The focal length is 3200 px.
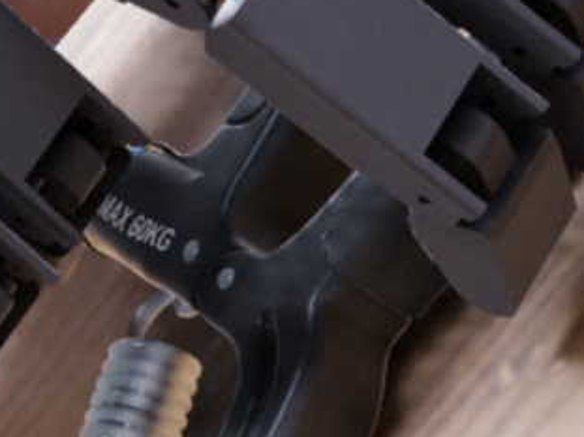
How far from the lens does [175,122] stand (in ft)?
1.96

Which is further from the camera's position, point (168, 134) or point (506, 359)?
point (168, 134)

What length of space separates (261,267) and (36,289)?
0.166 feet

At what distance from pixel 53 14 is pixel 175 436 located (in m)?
0.38

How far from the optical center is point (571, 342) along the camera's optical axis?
488 millimetres

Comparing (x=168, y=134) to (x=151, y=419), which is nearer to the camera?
(x=151, y=419)

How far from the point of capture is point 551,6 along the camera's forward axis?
463mm

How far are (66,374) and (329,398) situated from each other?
92 mm

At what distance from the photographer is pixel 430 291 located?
0.51 metres

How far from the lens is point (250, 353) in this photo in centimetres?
50.9

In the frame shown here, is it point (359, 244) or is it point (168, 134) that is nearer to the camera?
point (359, 244)

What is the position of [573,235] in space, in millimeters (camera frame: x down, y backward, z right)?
(3, -500, 44)

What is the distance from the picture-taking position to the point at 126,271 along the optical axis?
582mm

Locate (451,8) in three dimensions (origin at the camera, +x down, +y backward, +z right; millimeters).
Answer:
(-30, -464, 23)

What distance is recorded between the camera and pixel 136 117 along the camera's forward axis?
606 millimetres

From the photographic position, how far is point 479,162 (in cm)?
45.5

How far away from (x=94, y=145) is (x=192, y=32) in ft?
0.42
